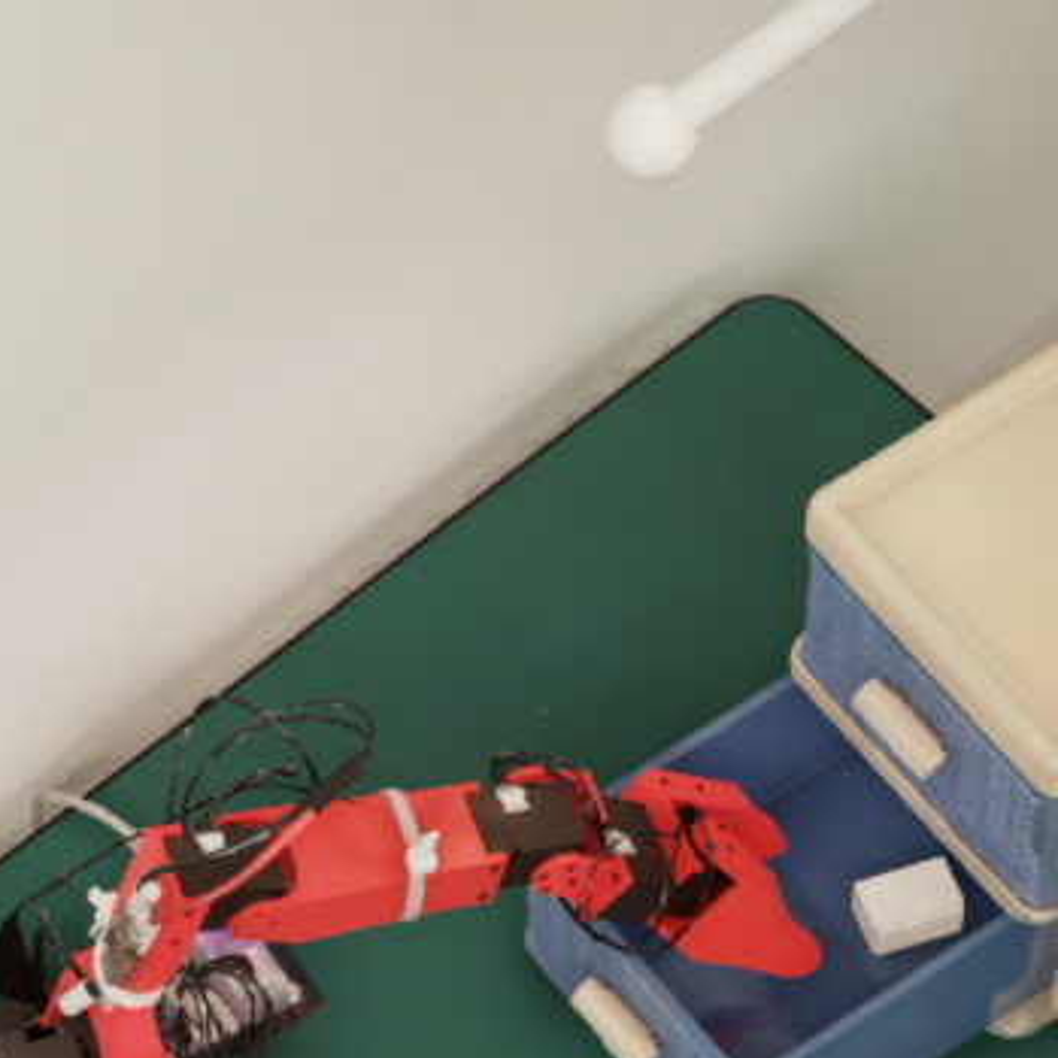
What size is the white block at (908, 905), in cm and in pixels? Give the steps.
Actual size ≈ 3.4 cm
Endpoints: (858, 921), (957, 891)
Size in pixels = √((957 − 858)² + (921 − 891)²) = 103 px
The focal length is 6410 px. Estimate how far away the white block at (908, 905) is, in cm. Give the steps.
Distance = focal length × actual size / size in pixels = 6410 × 3.4 / 103 = 211.6 cm
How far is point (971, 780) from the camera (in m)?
2.01
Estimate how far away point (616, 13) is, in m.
2.08
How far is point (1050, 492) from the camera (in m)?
2.01
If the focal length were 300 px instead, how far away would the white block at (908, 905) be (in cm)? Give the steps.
Distance = focal length × actual size / size in pixels = 300 × 3.4 / 103 = 9.9 cm
